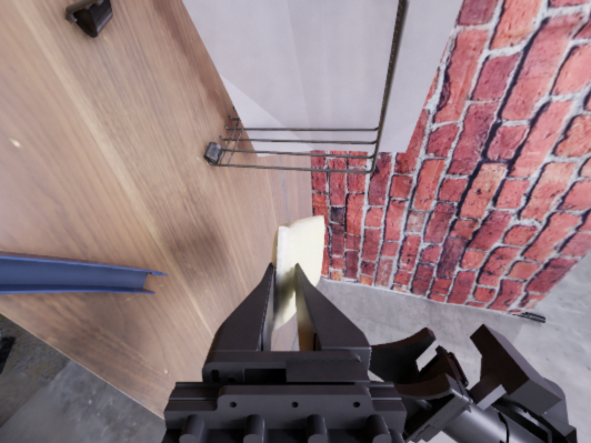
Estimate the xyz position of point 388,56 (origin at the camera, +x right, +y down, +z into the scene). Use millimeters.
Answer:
(80, -147, 206)

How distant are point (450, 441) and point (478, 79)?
3.176ft

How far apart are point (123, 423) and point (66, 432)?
0.19 meters

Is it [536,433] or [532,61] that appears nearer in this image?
[536,433]

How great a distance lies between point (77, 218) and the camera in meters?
0.16

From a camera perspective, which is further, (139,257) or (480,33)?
(480,33)

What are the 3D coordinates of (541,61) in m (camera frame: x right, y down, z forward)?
(0.512, -0.337, 0.516)

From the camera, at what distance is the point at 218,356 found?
0.267 ft

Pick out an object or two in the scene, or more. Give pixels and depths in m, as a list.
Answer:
- dark wire file holder (403, 7): 0.114 m

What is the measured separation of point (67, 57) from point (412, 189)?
825 mm

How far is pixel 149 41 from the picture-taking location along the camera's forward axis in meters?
0.20

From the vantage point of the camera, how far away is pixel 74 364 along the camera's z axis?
834 mm

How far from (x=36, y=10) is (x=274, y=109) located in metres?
0.21

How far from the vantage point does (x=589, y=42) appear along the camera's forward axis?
48.6 cm

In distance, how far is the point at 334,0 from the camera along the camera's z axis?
17.6 cm

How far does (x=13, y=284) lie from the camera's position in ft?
0.41

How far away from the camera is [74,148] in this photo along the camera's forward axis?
15.2cm

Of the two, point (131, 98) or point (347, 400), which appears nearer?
point (347, 400)
